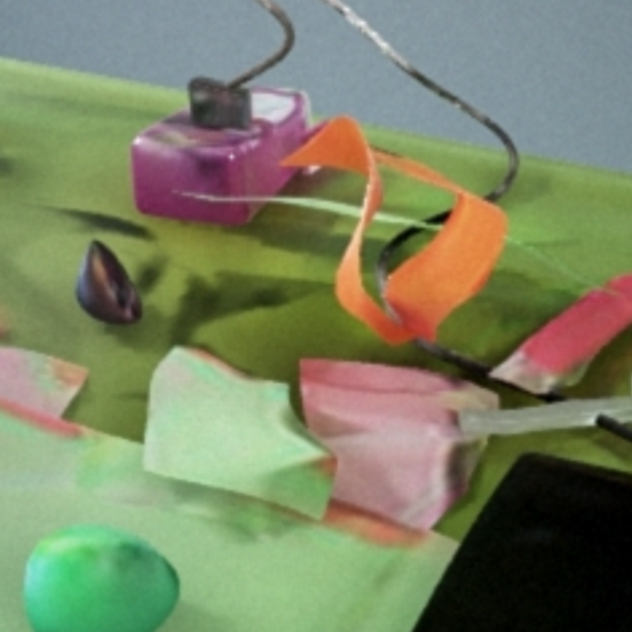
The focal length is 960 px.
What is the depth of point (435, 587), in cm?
22.2
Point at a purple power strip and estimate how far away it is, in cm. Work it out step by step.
Location: (242, 137)
Edge pixels: (216, 224), (236, 88)
Size in the image = sqrt((236 - 216)^2 + (224 - 88)^2) = 137 px
Actual size ≈ 6.4 cm
Distance from the camera = focal length * actual size / size in the image = 960 * 6.4 / 137 = 44.8 cm
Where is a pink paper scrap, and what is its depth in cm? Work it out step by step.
Location: (421, 475)
Edge pixels: (305, 411), (477, 463)
Size in the image = sqrt((477 - 305)^2 + (463 - 411)^2) = 180 px
Actual size ≈ 5.2 cm
Distance from the camera = focal length * actual size / size in the image = 960 * 5.2 / 180 = 27.7 cm
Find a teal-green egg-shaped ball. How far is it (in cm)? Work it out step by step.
Location: (121, 595)
Edge pixels: (24, 591), (178, 591)
Size in the image = 178 - 24 = 154 px
Actual size ≈ 3.1 cm
Distance from the camera = focal length * actual size / size in the image = 960 * 3.1 / 154 = 19.3 cm
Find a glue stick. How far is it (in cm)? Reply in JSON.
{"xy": [625, 413], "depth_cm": 30.0}
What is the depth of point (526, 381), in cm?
30.1
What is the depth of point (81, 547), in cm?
19.6
